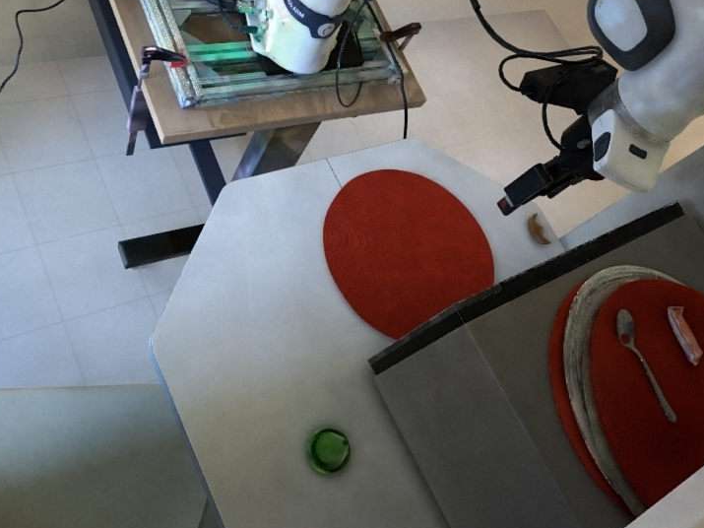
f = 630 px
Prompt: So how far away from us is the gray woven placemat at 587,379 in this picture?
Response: approx. 84.7 cm

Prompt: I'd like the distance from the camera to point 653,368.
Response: approx. 91.1 cm

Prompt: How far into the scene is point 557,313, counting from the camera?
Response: approx. 89.6 cm

